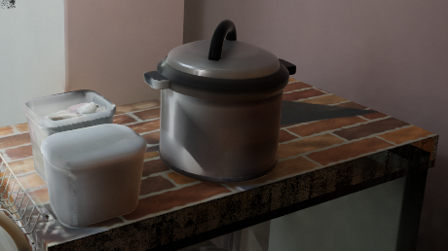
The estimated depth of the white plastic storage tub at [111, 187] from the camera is 100 centimeters.
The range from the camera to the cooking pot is 109 centimeters.
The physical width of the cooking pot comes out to 25 centimeters.
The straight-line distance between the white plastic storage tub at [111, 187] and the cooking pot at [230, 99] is 27 centimeters.
